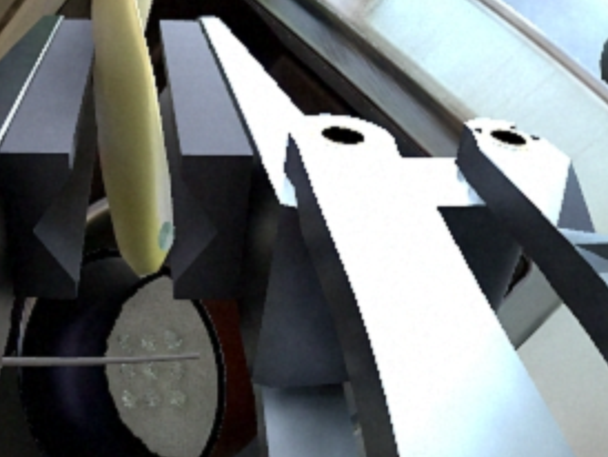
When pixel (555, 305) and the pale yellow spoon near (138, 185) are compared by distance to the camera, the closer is the pale yellow spoon near (138, 185).
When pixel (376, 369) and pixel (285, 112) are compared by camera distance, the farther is pixel (285, 112).
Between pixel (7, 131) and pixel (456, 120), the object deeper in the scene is pixel (456, 120).
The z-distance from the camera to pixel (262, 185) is 58 millimeters.
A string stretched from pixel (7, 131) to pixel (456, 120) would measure 312 millimeters.
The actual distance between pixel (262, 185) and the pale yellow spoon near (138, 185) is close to 23 millimeters.
